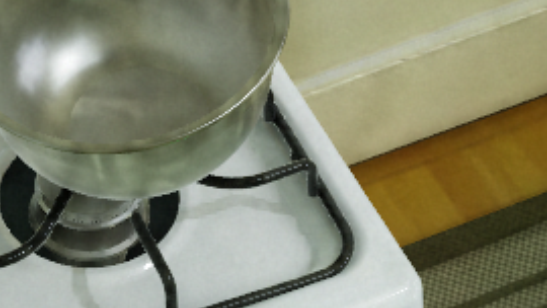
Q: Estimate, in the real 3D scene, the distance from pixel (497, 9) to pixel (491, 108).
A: About 0.16 meters.
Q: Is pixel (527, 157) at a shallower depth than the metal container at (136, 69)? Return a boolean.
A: False
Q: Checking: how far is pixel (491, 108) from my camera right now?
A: About 2.50 meters.
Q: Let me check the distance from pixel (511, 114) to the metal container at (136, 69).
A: About 1.32 meters.
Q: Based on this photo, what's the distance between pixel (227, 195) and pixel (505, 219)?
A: About 1.18 meters.
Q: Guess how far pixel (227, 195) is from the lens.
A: About 1.26 meters.
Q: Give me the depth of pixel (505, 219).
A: About 2.40 meters.
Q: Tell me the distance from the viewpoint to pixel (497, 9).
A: About 2.38 meters.
